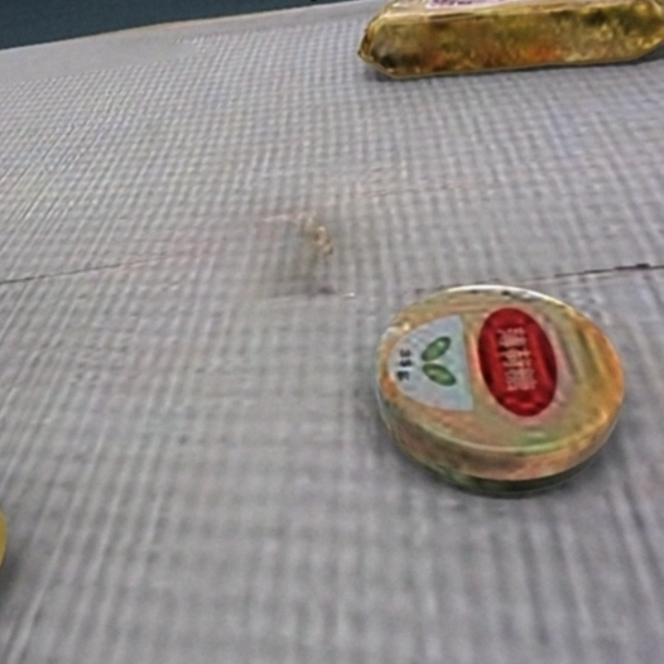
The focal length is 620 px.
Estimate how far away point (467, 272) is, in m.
0.28
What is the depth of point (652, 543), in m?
0.18
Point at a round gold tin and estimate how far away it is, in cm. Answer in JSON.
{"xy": [500, 371], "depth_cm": 20.4}
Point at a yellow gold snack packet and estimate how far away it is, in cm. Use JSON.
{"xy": [573, 24], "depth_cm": 38.6}
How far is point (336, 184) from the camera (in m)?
0.35
